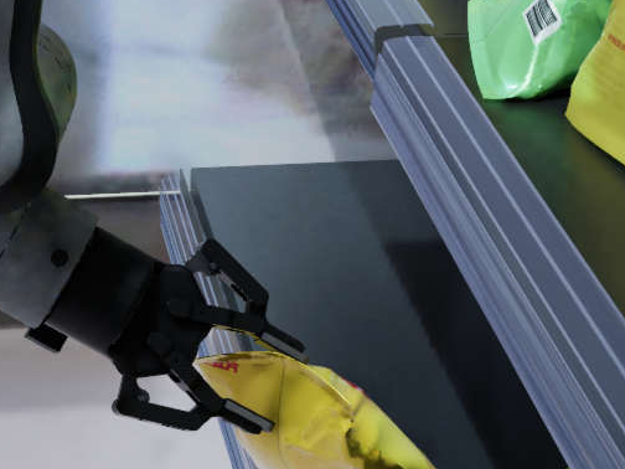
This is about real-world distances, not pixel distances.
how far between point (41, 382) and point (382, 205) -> I get 0.40 m.
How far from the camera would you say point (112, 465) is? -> Close to 2.22 m.
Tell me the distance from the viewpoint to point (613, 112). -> 1.25 m.
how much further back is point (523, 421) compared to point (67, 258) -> by 0.40 m
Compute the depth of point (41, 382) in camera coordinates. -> The depth is 2.37 m.
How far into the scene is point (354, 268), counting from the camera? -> Looks like 2.17 m.
